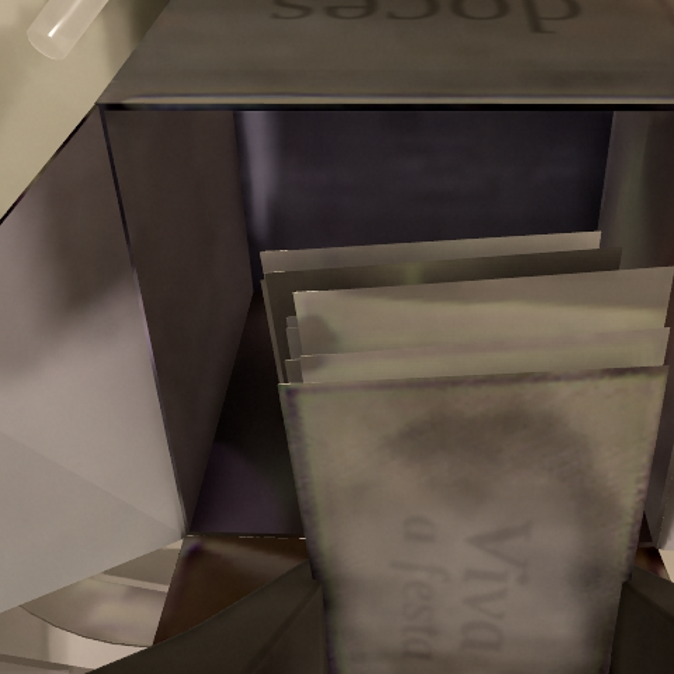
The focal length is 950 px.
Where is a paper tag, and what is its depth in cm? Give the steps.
Location: (426, 583)
Endpoints: (305, 535), (641, 519)
Size in pixels = √((641 − 305)² + (535 − 519)²) = 336 px
True size ≈ 3.0 cm
Depth = focal length × true size / size in pixels = 950 × 3.0 / 336 = 8.5 cm
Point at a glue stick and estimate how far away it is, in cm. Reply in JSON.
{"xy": [51, 38], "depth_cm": 16.3}
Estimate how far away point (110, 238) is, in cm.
11.4
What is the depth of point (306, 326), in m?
0.08
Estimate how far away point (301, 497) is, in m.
0.08
